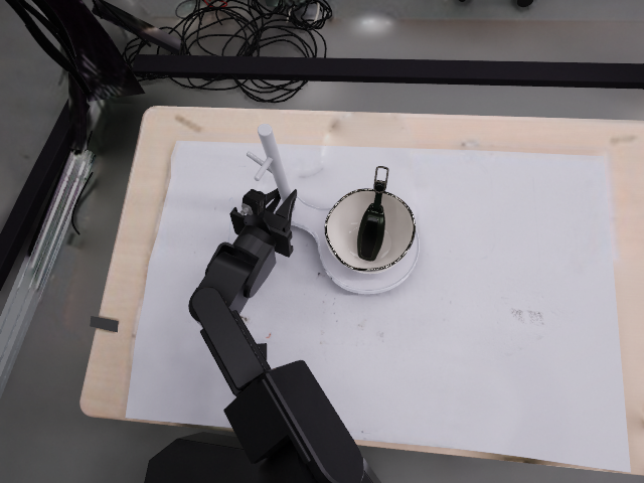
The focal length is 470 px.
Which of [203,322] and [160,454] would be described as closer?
[203,322]

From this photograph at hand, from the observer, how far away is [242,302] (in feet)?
2.299

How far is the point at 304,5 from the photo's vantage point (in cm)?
191.5

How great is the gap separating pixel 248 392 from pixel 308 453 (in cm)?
10.5

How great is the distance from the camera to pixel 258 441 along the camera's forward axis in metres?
0.578

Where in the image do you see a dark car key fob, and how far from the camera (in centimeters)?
(368, 232), 75.1 centimeters

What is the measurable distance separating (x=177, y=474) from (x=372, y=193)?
915 millimetres

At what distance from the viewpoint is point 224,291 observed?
2.196 ft

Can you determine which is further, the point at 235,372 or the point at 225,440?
the point at 225,440

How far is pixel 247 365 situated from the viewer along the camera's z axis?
0.611 metres

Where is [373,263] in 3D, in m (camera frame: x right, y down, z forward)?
(0.085, 0.035, 0.775)

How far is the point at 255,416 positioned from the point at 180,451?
0.765 meters

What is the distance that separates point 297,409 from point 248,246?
24.6 cm

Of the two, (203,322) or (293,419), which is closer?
(293,419)

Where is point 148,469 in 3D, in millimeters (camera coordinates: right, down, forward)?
(-443, 581, 1210)

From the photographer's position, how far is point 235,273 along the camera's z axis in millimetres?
681

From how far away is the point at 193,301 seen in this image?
25.65 inches

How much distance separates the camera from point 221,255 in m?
0.700
